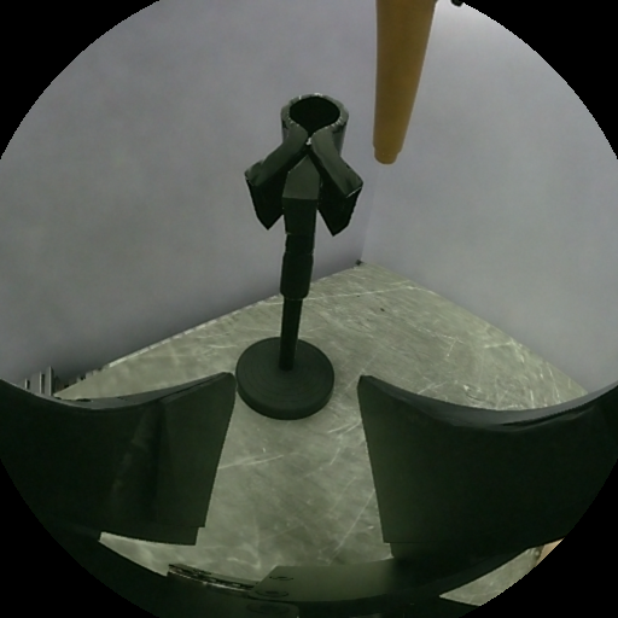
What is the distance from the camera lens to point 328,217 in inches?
5.22

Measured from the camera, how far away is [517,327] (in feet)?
1.30

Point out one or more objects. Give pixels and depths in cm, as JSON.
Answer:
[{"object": "golden-brown microphone", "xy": [401, 97], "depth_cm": 11.3}, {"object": "black round-based stand", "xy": [324, 176], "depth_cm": 12.6}]

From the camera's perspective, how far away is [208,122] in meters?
0.21

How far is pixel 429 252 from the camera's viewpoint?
51.1cm

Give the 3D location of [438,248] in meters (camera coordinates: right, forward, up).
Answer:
(0.307, 0.490, 0.144)

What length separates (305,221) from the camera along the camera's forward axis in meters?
0.11

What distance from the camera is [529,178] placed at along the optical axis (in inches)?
11.02

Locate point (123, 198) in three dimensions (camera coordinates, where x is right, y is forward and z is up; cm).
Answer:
(-20.9, 18.8, 12.4)

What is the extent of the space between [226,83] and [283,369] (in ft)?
1.21

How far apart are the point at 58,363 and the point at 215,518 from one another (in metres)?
0.28

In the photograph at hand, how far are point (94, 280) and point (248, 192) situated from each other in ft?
0.81

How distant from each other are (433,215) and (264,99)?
430 millimetres

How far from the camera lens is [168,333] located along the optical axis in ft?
1.04

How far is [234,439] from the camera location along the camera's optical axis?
0.18 m

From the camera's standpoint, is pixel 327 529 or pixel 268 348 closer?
pixel 327 529

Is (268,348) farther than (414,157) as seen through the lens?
No

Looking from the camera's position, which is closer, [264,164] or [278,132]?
[264,164]
